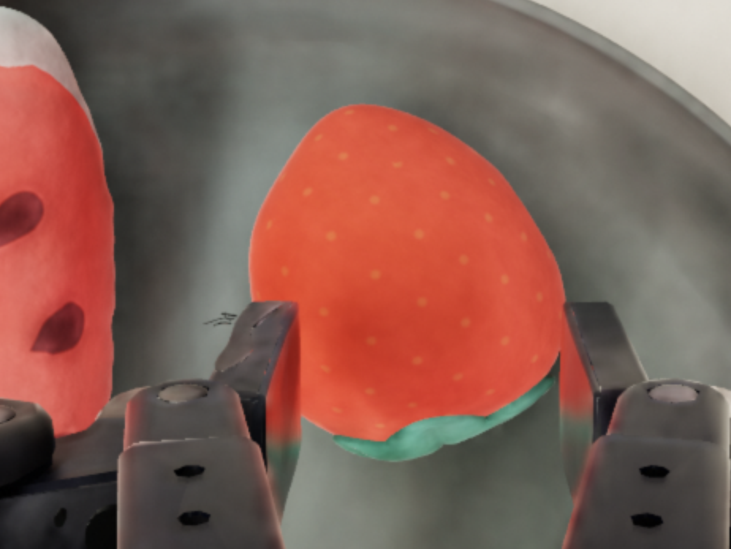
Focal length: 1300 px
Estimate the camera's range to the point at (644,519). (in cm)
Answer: 9.7 cm
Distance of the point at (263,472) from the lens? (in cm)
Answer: 10.8 cm
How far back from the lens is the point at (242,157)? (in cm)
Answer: 24.6 cm
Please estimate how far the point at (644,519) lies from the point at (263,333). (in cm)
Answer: 7.5 cm
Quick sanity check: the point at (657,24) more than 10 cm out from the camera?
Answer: yes
